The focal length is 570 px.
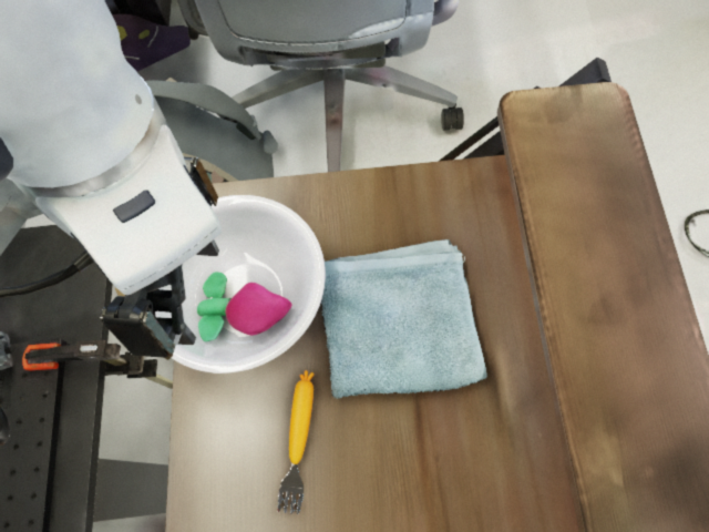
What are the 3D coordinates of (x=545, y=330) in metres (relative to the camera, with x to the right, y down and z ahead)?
(0.176, 0.060, 0.521)

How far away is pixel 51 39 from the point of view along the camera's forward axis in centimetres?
22.5

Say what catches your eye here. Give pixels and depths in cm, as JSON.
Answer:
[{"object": "light blue towel", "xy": [419, 347], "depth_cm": 63.3}, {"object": "fork", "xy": [298, 427], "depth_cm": 61.4}, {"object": "pink toy", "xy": [249, 310], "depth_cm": 63.6}]

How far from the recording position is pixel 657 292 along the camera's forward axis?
529 millimetres

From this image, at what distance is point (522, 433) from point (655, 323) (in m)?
0.185

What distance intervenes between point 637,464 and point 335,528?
0.302 meters

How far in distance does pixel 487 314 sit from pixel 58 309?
20.02 inches

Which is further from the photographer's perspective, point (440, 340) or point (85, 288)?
point (85, 288)

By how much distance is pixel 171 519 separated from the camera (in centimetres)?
60.5

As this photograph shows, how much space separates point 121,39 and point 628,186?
4.826ft

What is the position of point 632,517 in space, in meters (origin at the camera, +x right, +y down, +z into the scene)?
(0.226, 0.205, 0.461)

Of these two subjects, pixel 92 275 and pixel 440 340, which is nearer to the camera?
pixel 440 340

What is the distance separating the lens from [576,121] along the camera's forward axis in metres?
0.603

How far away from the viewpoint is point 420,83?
4.916 ft

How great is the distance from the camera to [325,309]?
2.138 feet

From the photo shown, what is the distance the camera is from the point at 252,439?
63.0 centimetres

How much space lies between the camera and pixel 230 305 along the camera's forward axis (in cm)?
64.5

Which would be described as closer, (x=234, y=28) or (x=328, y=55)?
(x=234, y=28)
